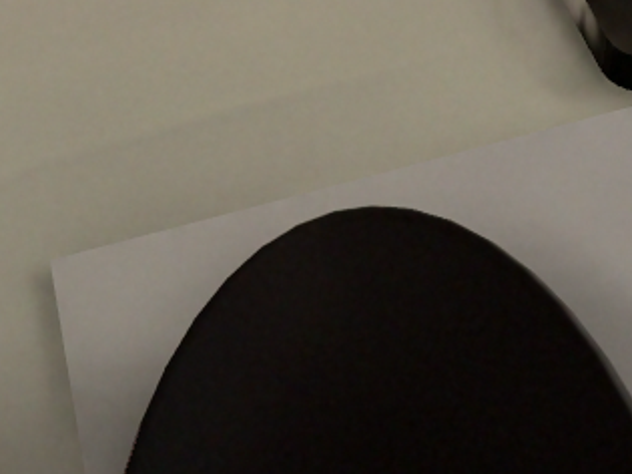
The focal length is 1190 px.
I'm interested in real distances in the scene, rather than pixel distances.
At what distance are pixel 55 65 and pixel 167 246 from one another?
1.99 inches

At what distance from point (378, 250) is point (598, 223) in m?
0.057

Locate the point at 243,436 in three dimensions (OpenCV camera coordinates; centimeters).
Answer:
(-0.8, 2.1, 12.4)

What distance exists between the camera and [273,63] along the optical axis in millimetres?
213

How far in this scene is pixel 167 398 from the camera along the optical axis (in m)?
0.127

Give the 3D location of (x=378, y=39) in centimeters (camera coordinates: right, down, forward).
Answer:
(1.1, -3.6, 21.4)

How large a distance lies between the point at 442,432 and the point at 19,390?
0.256 ft

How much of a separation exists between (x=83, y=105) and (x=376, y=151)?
0.053 metres

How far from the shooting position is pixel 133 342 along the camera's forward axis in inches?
6.94

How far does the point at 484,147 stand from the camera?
0.193m

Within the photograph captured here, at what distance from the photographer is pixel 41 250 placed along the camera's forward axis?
192 mm

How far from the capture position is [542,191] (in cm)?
18.6

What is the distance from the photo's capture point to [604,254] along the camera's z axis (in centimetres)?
17.8

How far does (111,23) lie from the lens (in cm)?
22.3

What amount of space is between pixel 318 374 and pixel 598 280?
0.064m

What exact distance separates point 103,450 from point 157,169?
5.3cm

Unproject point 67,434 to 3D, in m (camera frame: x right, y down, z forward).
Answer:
(-0.036, 0.028, 0.171)

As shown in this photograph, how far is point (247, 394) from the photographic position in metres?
0.127
